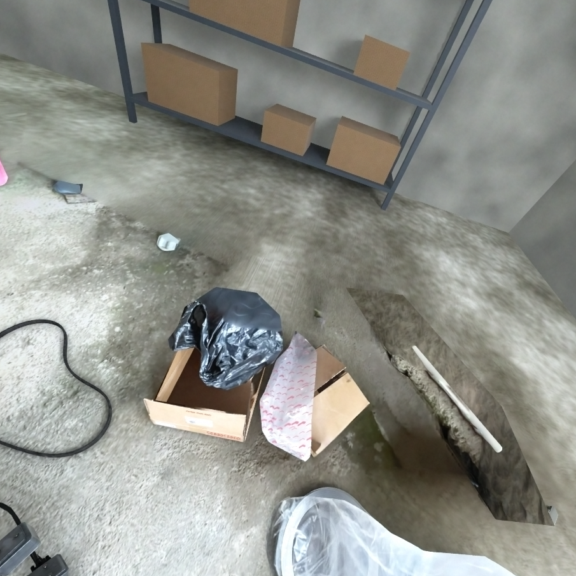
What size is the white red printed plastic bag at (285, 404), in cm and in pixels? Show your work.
True span ≈ 33.8 cm
Opposite edges: (283, 449), (290, 341)
Apparent span = √((290 - 283)² + (449 - 341)²) = 108 px
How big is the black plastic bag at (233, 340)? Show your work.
True span ≈ 29.5 cm
Opposite edges: (194, 301), (260, 368)
Apparent span = √((260 - 194)² + (368 - 301)²) = 94 px
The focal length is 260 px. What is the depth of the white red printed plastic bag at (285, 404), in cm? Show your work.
Distance = focal length × true span / apparent span = 260 × 33.8 / 108 = 81.4 cm
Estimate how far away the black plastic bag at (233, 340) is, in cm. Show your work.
Distance = focal length × true span / apparent span = 260 × 29.5 / 94 = 81.6 cm
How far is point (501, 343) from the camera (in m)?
1.432
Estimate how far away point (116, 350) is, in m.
0.859
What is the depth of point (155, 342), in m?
0.912
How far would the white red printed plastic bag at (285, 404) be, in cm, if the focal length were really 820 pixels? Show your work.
Distance = focal length × true span / apparent span = 820 × 33.8 / 108 = 256.6 cm
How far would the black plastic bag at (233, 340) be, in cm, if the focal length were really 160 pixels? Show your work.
Distance = focal length × true span / apparent span = 160 × 29.5 / 94 = 50.2 cm
